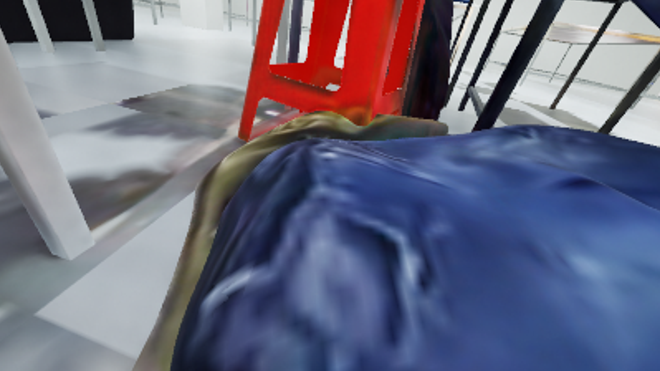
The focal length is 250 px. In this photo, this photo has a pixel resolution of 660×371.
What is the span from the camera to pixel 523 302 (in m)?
0.200

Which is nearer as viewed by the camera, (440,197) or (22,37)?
(440,197)

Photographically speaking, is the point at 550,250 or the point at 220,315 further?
the point at 550,250

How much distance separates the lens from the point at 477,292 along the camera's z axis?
193 millimetres

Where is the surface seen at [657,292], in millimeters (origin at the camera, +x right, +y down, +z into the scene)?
(252, 81, 209)

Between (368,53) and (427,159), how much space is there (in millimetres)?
229

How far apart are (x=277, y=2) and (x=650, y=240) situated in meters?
0.637

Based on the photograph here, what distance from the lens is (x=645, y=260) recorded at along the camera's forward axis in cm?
22.6

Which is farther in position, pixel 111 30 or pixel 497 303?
pixel 111 30

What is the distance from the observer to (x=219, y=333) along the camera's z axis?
0.566ft

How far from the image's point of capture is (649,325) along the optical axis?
0.196m

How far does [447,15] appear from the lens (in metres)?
0.767

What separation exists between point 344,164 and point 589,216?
25.2 centimetres

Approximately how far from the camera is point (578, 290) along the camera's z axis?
21.6 cm

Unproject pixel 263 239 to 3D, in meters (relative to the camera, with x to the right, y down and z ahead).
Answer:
(-0.053, 0.040, 0.193)

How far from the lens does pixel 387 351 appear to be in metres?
0.161

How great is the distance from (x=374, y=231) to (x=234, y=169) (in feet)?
1.057

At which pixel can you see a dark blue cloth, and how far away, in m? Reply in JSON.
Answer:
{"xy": [181, 356], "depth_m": 0.187}
